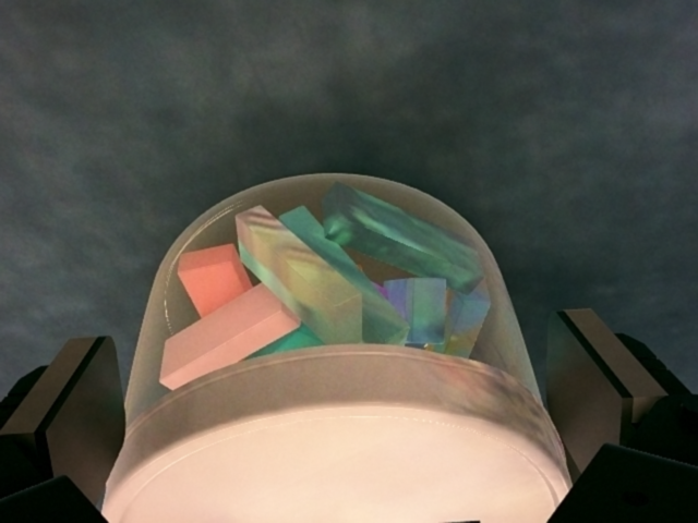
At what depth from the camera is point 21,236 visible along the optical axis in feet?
0.67

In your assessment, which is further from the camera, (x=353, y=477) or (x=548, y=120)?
(x=548, y=120)

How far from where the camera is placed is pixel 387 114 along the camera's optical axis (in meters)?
0.18

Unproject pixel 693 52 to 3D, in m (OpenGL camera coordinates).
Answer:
(0.076, 0.046, -0.177)

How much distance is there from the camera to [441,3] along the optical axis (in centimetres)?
16.6

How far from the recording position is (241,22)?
16.6 centimetres

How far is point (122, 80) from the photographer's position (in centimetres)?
17.4

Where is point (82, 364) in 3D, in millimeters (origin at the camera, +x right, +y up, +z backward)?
(-44, -17, -131)

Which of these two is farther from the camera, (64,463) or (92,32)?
(92,32)

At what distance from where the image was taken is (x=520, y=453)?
0.15 m

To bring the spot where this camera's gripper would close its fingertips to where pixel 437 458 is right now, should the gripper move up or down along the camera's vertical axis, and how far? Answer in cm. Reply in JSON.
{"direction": "down", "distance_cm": 1.8}

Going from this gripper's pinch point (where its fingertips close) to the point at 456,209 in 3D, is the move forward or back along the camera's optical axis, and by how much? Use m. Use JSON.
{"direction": "forward", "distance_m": 0.051}

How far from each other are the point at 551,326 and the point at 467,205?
2.49 inches

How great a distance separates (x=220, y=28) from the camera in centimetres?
16.7

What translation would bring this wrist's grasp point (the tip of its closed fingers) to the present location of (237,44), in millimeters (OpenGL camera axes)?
(-21, 65, -16)

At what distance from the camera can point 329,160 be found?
0.630ft

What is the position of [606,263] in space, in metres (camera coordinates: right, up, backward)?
(0.071, 0.000, -0.221)

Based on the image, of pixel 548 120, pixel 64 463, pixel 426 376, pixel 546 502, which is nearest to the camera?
pixel 64 463

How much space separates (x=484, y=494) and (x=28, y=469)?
94 mm

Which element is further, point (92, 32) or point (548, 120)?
point (548, 120)

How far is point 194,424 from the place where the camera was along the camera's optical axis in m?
0.14

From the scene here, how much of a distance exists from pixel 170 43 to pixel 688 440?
12.6 cm

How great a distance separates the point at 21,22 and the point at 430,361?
0.353 feet

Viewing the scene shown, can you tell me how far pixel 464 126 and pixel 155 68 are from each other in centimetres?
7.1

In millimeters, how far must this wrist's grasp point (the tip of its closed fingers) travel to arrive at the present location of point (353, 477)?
23

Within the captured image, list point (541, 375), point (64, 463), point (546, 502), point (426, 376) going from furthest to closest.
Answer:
point (541, 375), point (546, 502), point (426, 376), point (64, 463)
